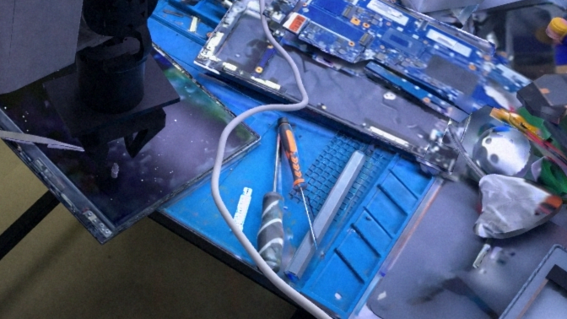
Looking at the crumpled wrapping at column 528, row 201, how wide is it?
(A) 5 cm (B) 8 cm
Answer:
B
